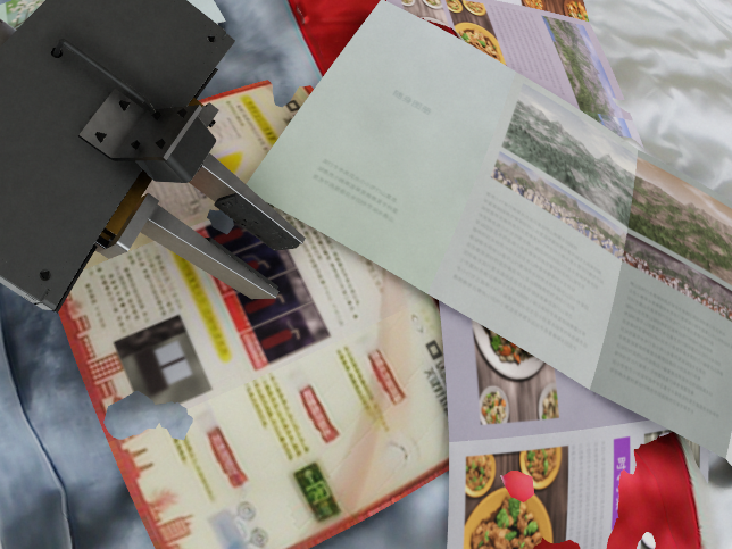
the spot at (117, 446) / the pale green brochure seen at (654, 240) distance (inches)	15.3
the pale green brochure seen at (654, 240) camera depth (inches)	13.8
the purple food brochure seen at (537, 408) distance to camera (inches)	11.4
